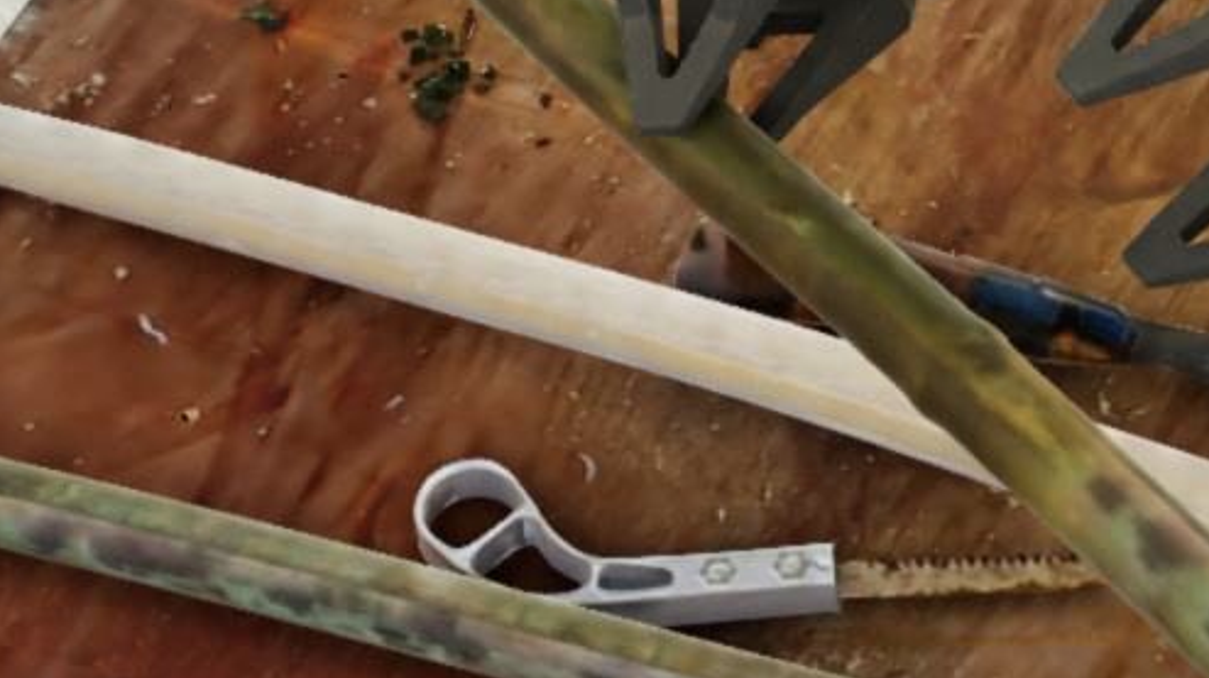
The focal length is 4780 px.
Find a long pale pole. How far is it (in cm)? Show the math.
Pixel: (813, 373)
Edges: (366, 290), (389, 210)
Size in pixels = √((389 − 366)² + (290 − 210)²) = 83 px
Real size ≈ 2.6 cm
Distance = focal length × real size ÷ size in pixels = 4780 × 2.6 ÷ 83 = 149.7 cm
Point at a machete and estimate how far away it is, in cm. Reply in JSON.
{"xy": [1080, 326], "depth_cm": 144.5}
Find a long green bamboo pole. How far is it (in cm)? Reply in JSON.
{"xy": [424, 603], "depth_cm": 138.3}
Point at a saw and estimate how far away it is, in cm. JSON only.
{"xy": [605, 586], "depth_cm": 141.2}
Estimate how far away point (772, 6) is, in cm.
126.5
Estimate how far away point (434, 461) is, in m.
1.452
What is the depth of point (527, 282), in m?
1.456
